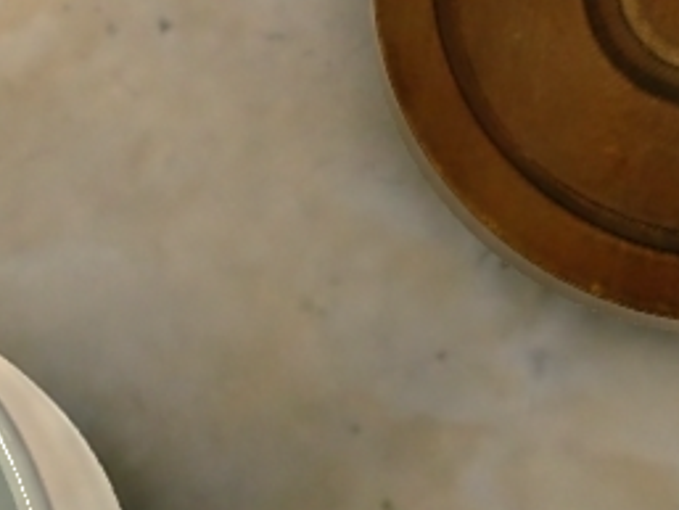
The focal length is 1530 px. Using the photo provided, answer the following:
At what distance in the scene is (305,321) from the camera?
0.811 ft

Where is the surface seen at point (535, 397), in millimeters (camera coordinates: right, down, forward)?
(31, 23, 246)

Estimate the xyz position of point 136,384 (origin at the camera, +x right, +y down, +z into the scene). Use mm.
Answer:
(-33, 21, 245)

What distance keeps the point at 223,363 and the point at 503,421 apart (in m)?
0.04

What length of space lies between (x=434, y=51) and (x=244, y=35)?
3.4 cm

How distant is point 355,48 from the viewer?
0.835ft

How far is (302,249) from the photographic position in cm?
24.9

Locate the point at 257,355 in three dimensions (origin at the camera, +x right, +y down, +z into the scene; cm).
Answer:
(-1.3, 1.6, 24.6)

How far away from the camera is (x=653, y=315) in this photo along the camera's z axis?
9.33 inches

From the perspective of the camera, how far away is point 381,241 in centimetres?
25.0

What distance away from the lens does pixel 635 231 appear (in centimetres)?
24.1

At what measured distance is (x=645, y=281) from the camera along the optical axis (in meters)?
0.24

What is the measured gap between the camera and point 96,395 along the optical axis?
245 millimetres

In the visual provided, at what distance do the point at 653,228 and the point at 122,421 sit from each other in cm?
8.9

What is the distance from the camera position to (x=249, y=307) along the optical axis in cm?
24.7
